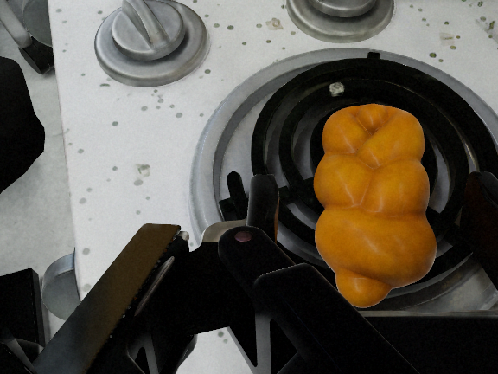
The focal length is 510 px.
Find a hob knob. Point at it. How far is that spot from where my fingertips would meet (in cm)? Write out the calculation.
Where the fingertips would meet: pixel (367, 192), depth ~ 17.1 cm
Hob knob: pixel (142, 29), depth ~ 23.1 cm
Ahead = object depth - fingertip depth = 23.1 - 17.1 = 6.0 cm
Right of the fingertips ~ -9.0 cm
Down from the fingertips ~ -7.5 cm
Distance = sqrt(ahead**2 + right**2 + down**2) = sqrt(6.0**2 + (-9.0)**2 + (-7.5)**2) = 13.2 cm
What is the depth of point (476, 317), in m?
0.099
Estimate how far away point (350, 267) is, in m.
0.155
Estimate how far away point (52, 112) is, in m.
0.948
